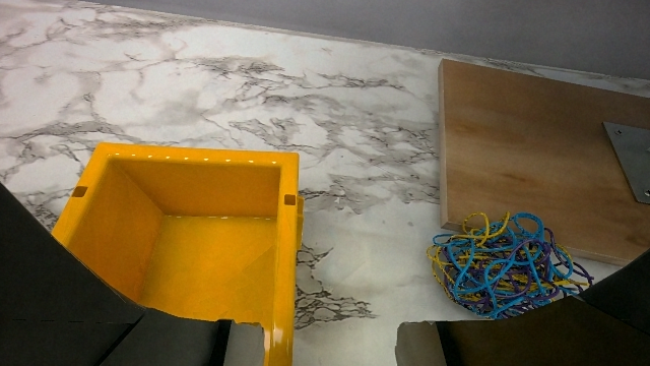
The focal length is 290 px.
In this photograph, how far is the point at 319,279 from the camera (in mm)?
221

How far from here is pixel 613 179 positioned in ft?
0.901

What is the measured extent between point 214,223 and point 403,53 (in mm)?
312

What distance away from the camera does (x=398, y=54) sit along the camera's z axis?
376 mm

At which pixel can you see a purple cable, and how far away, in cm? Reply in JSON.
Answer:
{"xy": [519, 294], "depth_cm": 17.4}

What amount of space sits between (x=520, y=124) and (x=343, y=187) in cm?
20.2

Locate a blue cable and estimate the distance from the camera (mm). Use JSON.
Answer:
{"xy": [447, 245], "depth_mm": 218}

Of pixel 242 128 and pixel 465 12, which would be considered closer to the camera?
pixel 242 128

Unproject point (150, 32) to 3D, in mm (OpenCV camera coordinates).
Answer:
(-217, -188, 362)

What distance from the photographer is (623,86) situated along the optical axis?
0.376 metres

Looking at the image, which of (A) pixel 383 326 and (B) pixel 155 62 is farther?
(B) pixel 155 62

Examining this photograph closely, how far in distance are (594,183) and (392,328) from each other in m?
0.236

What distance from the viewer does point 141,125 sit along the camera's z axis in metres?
0.284

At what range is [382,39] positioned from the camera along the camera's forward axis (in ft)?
1.328

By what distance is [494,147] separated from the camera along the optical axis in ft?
0.932

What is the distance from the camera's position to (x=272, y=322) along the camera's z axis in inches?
5.15

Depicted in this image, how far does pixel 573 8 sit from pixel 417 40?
0.176m

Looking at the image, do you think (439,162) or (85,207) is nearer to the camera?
(85,207)

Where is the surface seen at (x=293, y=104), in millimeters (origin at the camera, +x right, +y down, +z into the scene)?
(-35, -85, 315)
